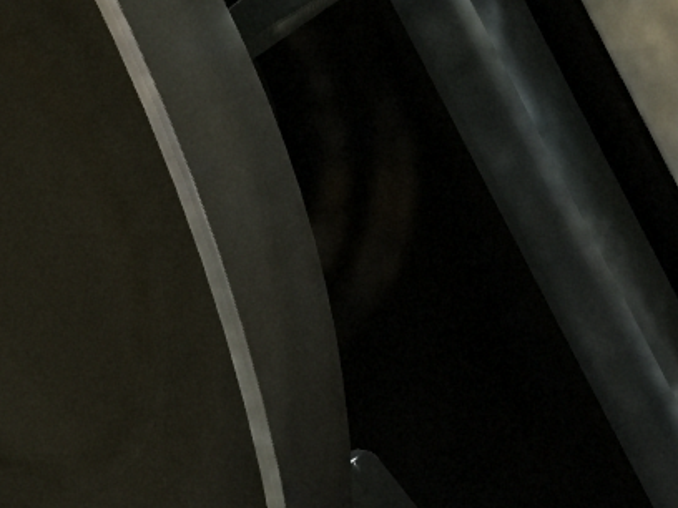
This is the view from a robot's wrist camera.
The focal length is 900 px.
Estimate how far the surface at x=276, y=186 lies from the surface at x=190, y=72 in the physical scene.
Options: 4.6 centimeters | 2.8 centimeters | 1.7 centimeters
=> 1.7 centimeters
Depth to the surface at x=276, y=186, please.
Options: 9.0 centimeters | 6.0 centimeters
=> 9.0 centimeters
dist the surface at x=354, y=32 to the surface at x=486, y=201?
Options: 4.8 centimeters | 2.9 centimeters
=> 4.8 centimeters
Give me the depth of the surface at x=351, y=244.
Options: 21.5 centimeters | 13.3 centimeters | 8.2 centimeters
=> 21.5 centimeters
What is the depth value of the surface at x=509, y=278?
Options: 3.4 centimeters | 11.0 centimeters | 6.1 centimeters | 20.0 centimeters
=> 20.0 centimeters
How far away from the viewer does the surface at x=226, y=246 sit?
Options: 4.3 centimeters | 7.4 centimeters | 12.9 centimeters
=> 7.4 centimeters
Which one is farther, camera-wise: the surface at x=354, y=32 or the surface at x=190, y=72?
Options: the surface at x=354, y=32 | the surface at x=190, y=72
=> the surface at x=354, y=32
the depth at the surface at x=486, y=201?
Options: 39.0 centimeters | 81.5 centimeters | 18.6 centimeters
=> 18.6 centimeters
